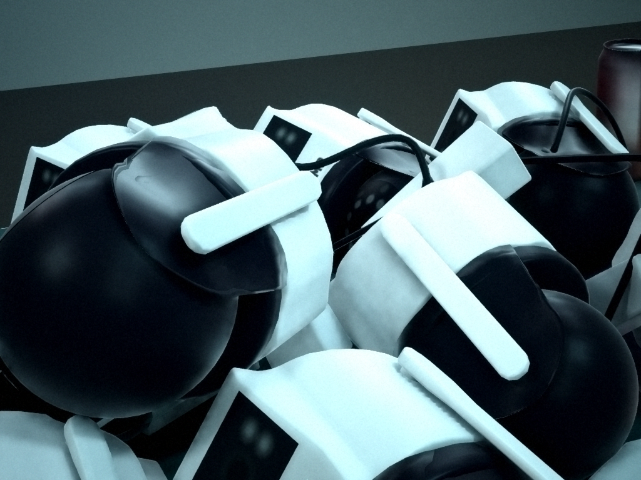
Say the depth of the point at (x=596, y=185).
25.4 inches

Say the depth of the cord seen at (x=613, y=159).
22.7 inches

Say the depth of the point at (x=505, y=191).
24.0 inches

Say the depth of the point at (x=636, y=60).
33.1 inches

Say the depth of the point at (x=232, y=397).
15.7 inches

